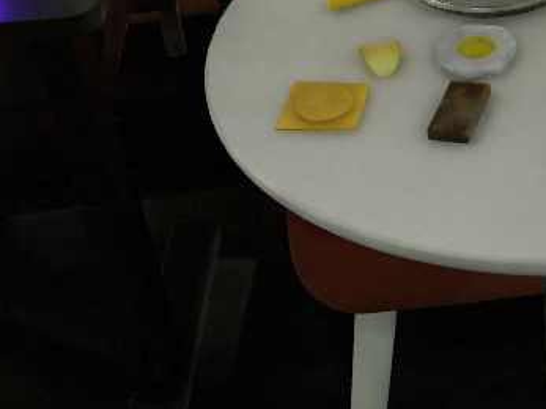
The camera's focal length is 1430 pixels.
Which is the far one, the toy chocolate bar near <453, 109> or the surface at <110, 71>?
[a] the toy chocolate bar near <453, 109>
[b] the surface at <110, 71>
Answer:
[b]
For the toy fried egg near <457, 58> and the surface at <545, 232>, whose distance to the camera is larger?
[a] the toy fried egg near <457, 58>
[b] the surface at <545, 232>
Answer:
[a]
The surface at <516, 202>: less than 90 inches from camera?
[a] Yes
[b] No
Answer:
[a]
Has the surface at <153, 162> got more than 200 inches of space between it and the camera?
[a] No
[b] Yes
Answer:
[a]
